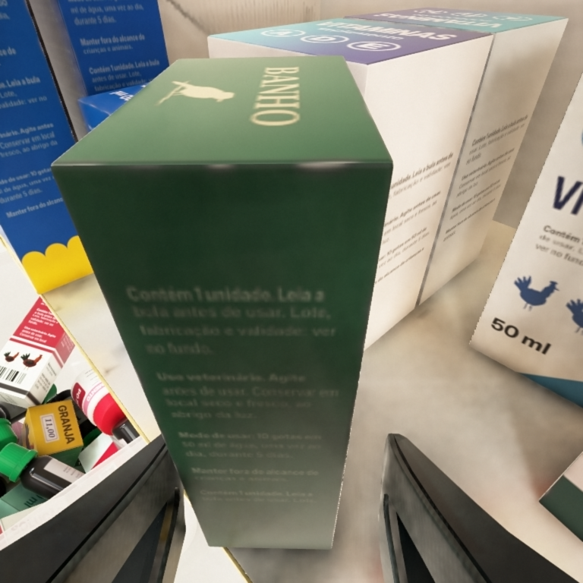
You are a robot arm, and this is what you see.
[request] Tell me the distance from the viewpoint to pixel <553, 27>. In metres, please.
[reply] approx. 0.130 m
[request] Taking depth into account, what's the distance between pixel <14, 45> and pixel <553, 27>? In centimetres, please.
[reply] approx. 17.7 cm
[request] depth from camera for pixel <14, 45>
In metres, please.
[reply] approx. 0.131 m
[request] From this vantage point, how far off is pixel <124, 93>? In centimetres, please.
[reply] approx. 13.8 cm
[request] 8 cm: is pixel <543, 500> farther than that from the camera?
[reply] yes
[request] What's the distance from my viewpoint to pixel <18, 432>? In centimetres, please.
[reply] approx. 40.0 cm
